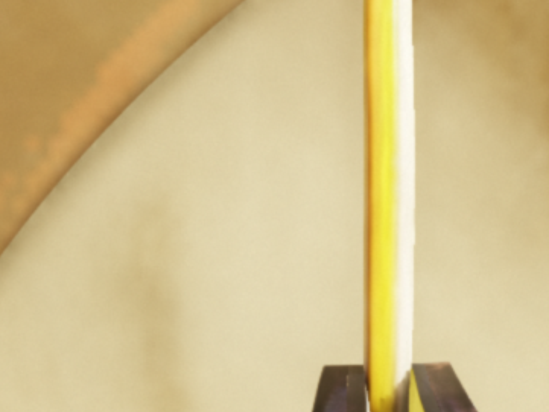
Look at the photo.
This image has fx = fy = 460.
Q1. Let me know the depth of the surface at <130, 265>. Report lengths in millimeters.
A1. 123 millimeters.

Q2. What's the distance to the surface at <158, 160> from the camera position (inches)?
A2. 4.8 inches.

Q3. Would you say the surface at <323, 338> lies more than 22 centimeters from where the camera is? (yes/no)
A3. No.

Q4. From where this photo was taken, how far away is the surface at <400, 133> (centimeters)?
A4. 6.4 centimeters.

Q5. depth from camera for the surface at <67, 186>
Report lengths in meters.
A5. 0.123 meters.

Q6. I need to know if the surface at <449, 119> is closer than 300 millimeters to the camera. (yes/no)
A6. Yes.

